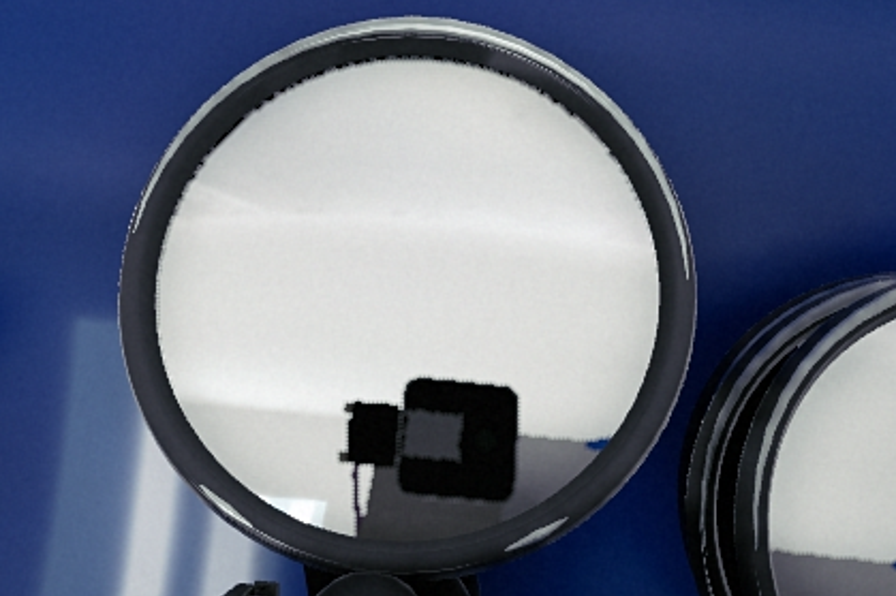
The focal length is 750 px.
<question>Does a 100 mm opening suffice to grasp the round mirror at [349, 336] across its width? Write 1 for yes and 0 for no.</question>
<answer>1</answer>
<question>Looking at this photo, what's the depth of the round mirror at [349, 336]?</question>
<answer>about 4.0 in</answer>
